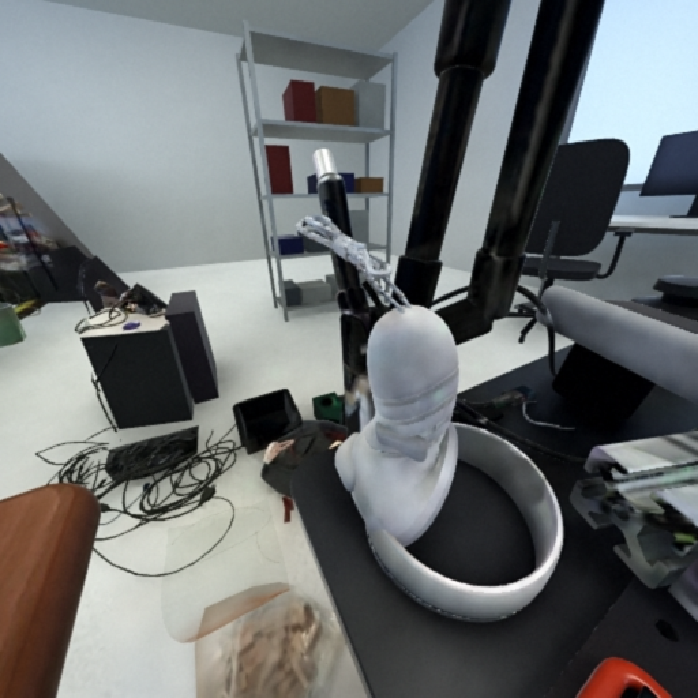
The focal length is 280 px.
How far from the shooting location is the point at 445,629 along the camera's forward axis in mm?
114

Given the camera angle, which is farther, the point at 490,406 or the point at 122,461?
the point at 122,461

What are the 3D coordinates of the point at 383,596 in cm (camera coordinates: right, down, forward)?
(1.5, 10.9, 12.4)

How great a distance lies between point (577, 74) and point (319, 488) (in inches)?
8.71

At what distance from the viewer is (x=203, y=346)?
1312mm

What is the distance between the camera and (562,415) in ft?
0.730

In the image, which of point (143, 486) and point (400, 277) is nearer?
point (400, 277)

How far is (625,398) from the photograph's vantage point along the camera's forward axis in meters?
0.193

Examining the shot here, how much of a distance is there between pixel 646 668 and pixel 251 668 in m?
0.777

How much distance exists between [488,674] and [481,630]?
1.2cm

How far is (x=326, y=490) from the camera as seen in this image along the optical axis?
172mm

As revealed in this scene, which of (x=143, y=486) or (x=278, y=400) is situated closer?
(x=143, y=486)

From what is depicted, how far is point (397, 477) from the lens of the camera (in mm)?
124

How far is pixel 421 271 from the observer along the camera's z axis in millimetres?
143

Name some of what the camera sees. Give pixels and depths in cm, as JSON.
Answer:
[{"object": "white ringed controller", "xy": [406, 432], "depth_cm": 11.8}]

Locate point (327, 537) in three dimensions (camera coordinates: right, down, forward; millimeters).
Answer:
(-11, 99, 147)

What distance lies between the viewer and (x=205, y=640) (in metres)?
0.629

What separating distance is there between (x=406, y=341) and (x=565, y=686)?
12.2 centimetres
